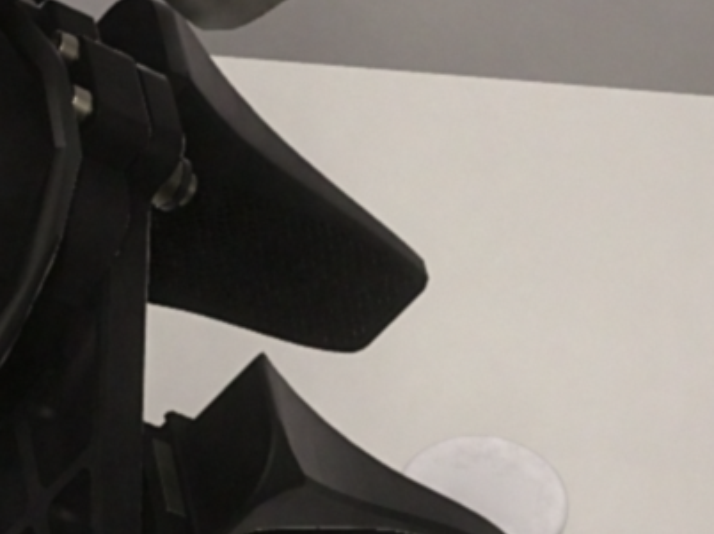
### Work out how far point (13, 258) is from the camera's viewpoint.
20.6 inches

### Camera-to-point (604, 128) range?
40.4 inches

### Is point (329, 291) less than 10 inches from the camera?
nope

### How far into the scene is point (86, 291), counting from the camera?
20.9 inches

